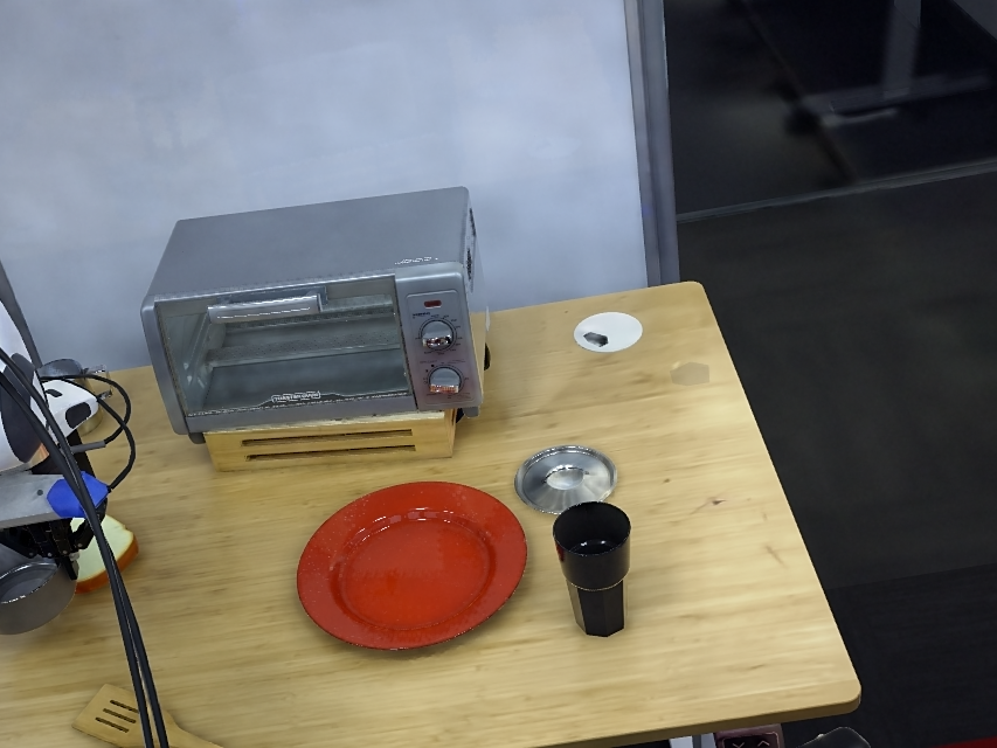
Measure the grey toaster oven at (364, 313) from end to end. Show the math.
True span ≈ 41.4 cm
Edge pixels: (146, 339), (487, 299)
Span in the image = √((487 − 146)² + (339 − 299)²) = 343 px
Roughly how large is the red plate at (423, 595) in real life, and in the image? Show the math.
True span ≈ 25.7 cm
Edge pixels: (298, 565), (525, 565)
Span in the image = 525 − 298 = 227 px
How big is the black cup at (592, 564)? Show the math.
True span ≈ 14.2 cm
Edge pixels: (592, 501), (592, 635)
Span in the image = 635 − 501 = 134 px
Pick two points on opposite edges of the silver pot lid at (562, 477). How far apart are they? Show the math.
True span ≈ 12.1 cm
Edge pixels: (516, 492), (613, 462)
Span in the image = √((613 − 516)² + (492 − 462)²) = 102 px
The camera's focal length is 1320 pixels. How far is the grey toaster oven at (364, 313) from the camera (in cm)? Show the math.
Depth = focal length × true span / span in the image = 1320 × 41.4 / 343 = 159.3 cm
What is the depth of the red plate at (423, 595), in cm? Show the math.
Depth = focal length × true span / span in the image = 1320 × 25.7 / 227 = 149.4 cm
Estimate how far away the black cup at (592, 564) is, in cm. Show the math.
Depth = focal length × true span / span in the image = 1320 × 14.2 / 134 = 139.9 cm
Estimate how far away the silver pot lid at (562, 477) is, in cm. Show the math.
Depth = focal length × true span / span in the image = 1320 × 12.1 / 102 = 156.6 cm
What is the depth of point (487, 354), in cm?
177.9
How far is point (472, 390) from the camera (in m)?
1.564
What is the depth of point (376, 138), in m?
1.922
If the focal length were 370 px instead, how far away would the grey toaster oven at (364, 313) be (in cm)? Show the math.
Depth = focal length × true span / span in the image = 370 × 41.4 / 343 = 44.7 cm
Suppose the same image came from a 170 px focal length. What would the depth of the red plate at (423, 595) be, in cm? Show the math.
Depth = focal length × true span / span in the image = 170 × 25.7 / 227 = 19.2 cm
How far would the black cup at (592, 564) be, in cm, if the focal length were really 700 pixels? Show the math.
Depth = focal length × true span / span in the image = 700 × 14.2 / 134 = 74.2 cm
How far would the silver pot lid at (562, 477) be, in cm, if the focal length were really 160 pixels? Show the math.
Depth = focal length × true span / span in the image = 160 × 12.1 / 102 = 19.0 cm
